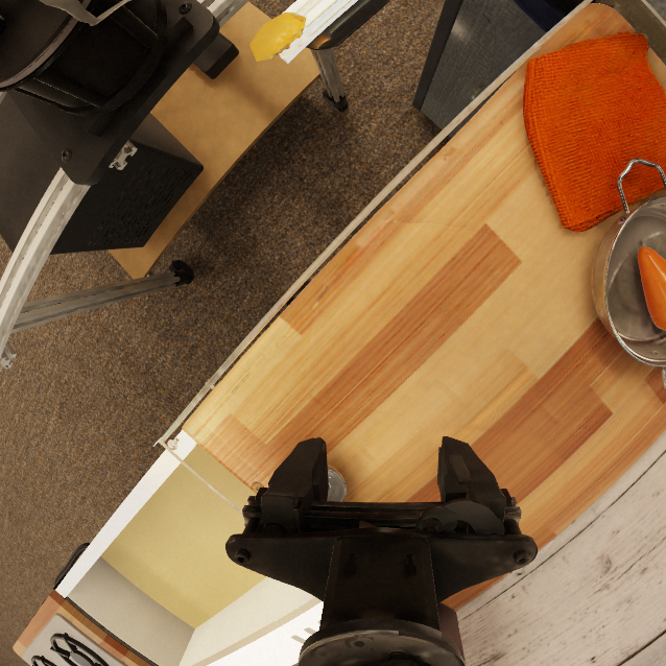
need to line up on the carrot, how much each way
158mm to the right and 80mm up should do it.
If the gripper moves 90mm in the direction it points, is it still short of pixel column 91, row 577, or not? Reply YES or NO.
YES
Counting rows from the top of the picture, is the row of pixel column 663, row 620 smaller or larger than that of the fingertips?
The row number is larger for pixel column 663, row 620.
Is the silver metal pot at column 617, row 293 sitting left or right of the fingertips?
The silver metal pot? right.
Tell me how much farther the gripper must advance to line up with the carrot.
About 39mm.
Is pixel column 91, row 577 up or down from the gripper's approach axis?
For pointing at pixel column 91, row 577, the required vertical shift in gripper coordinates is down.
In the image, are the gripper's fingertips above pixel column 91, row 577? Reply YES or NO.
YES.
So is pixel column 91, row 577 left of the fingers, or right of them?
Pixel column 91, row 577? left.
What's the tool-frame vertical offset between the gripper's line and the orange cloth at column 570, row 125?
Jog 164mm up.
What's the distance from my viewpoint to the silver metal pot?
233mm or so.
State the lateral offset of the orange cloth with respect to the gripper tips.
About 102mm to the right, I think.
